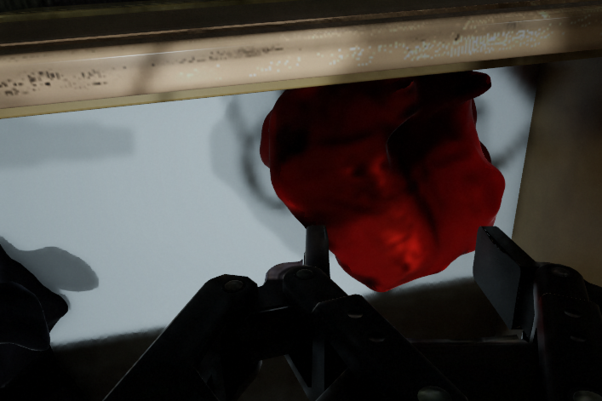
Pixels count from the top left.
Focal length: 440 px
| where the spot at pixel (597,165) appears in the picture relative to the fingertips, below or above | above |
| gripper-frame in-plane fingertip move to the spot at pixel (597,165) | 7.3 inches to the right, 0.6 inches down |
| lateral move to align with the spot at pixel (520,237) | 7.0 inches to the right |
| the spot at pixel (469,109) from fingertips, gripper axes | 3.2 inches to the right, 1.1 inches up, 7.0 inches forward |
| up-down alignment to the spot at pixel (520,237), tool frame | 4.6 inches down |
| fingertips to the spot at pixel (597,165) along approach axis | 6.9 inches |
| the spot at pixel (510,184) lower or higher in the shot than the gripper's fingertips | higher |
